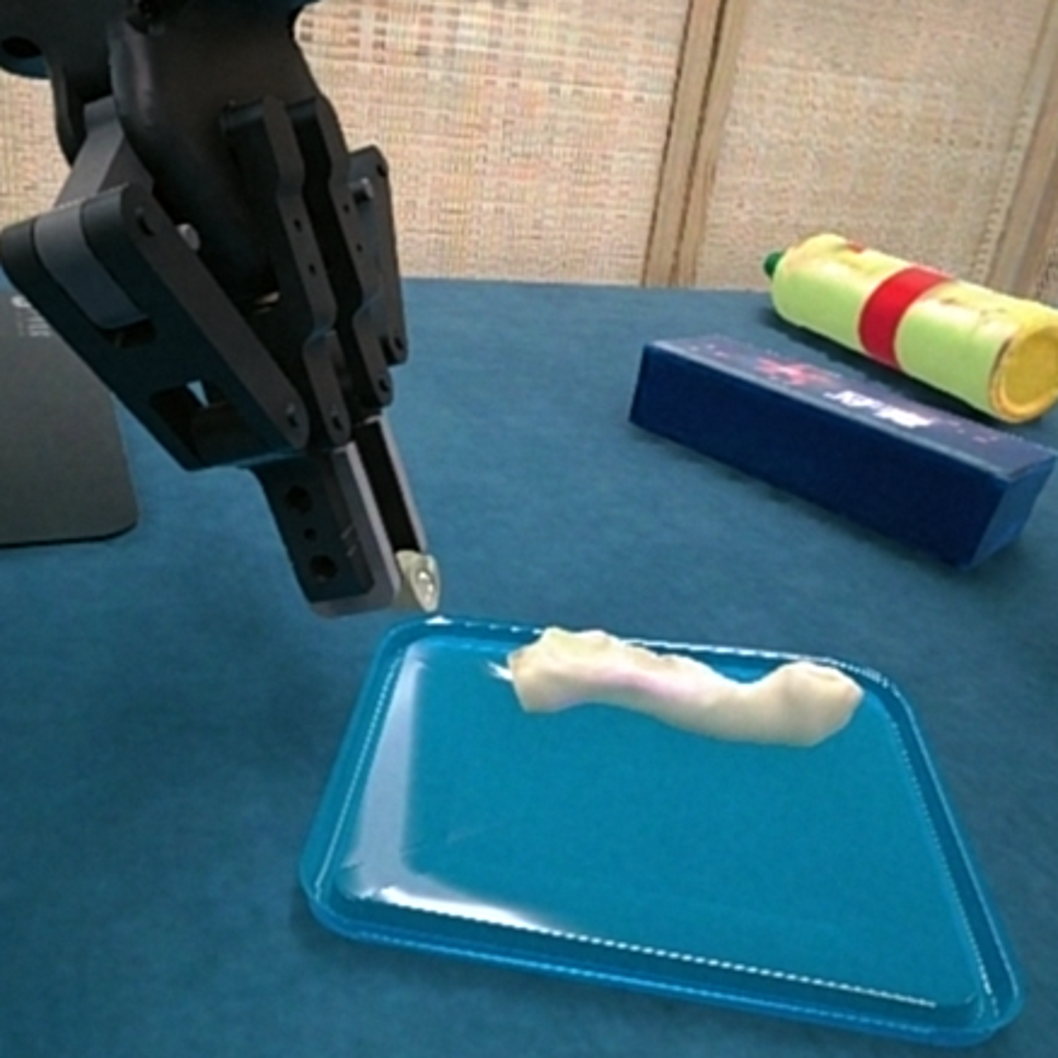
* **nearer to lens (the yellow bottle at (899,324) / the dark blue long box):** the dark blue long box
